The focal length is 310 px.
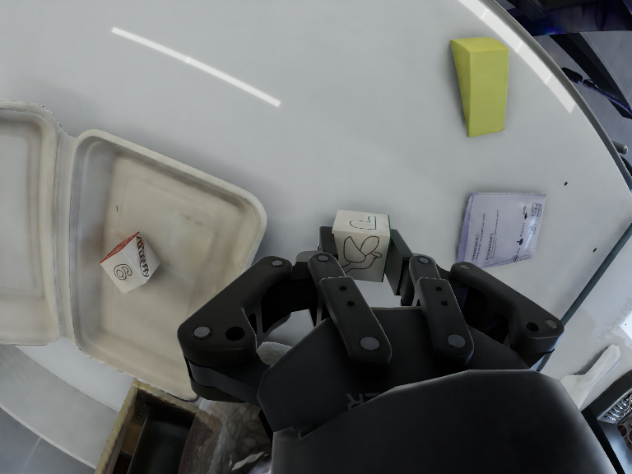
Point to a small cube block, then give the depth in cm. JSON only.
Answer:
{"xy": [137, 265], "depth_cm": 19.8}

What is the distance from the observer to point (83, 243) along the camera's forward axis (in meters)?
0.199

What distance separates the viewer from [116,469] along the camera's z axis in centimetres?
27.5

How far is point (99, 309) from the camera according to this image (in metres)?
0.251

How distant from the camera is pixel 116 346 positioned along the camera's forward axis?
264mm

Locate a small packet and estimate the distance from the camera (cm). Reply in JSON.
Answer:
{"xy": [504, 241], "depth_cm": 21.5}

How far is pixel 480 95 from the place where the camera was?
0.161 meters

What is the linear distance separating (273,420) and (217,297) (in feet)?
0.156

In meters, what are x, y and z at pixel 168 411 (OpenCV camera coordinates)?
(-0.179, 0.211, 0.308)

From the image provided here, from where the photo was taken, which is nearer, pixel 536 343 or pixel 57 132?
pixel 536 343

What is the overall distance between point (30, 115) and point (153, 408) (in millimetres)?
341

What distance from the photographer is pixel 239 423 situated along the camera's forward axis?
0.171m

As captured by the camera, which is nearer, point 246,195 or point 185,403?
point 246,195

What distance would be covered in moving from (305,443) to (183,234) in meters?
0.196

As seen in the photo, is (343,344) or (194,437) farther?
(194,437)

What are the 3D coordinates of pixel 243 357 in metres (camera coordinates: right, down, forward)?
(-0.020, 0.034, 0.082)

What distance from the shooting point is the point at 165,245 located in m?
0.219

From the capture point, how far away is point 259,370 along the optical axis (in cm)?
8.3

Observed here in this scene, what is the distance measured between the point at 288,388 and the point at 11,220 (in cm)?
29.2
